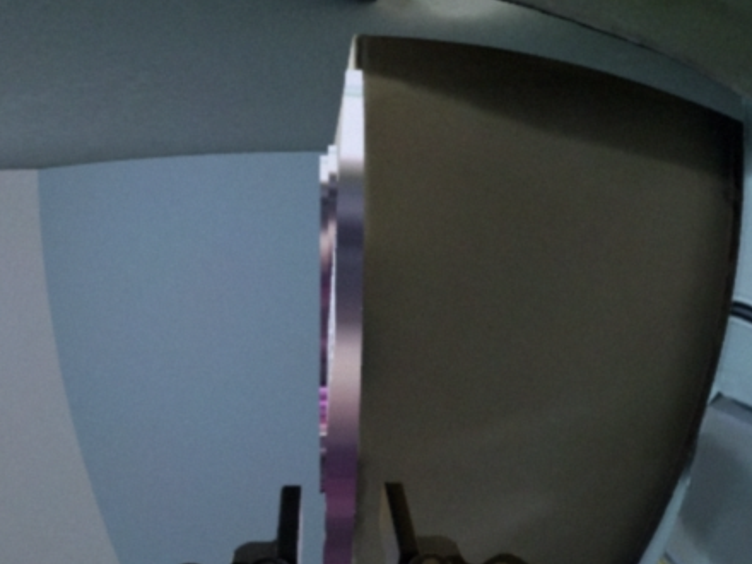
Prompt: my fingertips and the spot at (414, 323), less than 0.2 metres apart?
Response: Yes

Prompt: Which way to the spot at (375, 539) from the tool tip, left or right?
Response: The spot at (375, 539)? right.

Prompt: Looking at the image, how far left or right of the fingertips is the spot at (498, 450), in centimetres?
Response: Approximately 6.0 centimetres right.

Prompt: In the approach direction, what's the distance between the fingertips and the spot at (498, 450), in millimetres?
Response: 8 millimetres or so.

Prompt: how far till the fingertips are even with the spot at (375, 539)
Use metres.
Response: 0.010 metres ahead.

